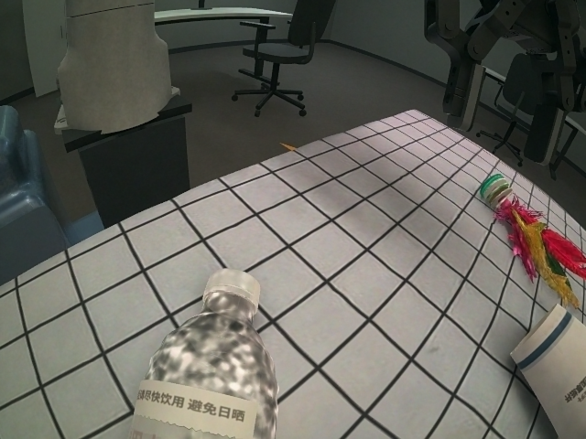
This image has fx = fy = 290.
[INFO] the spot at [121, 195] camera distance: 0.335 meters
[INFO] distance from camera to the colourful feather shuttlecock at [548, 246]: 0.214 meters
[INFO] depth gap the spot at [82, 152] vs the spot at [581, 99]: 0.158 meters
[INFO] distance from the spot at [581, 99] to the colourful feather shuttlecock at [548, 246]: 0.169 meters
